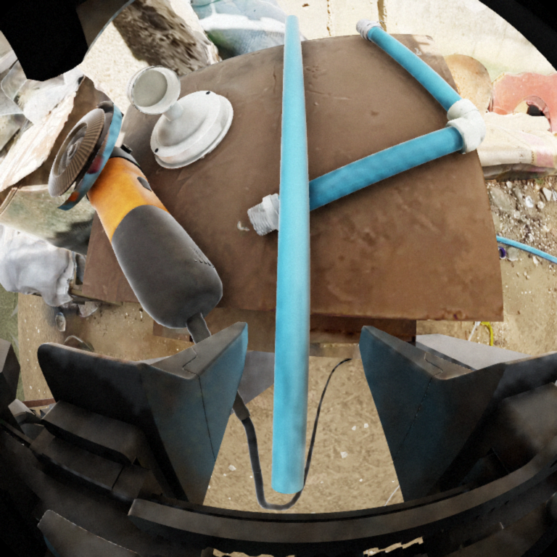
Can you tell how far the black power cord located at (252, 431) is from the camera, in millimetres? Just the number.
171

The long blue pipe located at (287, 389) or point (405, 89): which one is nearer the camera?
long blue pipe located at (287, 389)

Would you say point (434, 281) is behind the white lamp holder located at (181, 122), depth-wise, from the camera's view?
no

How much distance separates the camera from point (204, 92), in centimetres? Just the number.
24.5

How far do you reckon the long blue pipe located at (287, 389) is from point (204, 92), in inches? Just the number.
12.4

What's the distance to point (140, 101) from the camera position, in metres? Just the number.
0.211

